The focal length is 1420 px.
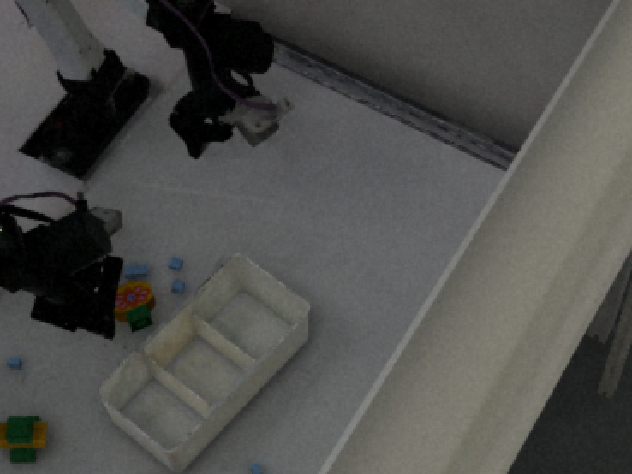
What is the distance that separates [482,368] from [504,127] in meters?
0.911

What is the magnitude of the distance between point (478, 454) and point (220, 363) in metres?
0.515

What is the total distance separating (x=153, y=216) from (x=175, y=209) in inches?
1.35

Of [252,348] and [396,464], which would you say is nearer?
[396,464]

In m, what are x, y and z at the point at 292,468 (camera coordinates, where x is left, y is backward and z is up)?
(0.032, -1.954, -0.314)

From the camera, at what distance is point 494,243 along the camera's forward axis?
1152 mm

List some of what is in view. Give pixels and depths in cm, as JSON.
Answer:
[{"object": "white container", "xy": [249, 332], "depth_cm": 205.5}]

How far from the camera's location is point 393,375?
3.377ft

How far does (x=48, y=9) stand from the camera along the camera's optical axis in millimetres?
1979

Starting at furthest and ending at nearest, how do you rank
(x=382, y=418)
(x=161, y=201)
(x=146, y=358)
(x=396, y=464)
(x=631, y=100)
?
(x=161, y=201)
(x=146, y=358)
(x=631, y=100)
(x=396, y=464)
(x=382, y=418)

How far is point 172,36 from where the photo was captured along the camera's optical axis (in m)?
1.879

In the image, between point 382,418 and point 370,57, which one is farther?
point 370,57

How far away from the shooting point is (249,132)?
192.0cm

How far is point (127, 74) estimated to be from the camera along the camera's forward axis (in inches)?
88.62

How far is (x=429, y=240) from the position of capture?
83.56 inches

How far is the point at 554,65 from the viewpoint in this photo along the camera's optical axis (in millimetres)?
2044

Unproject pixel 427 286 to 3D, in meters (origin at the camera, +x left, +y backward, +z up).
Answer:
(-0.163, -2.084, -0.073)

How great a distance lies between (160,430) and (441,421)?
0.763 meters
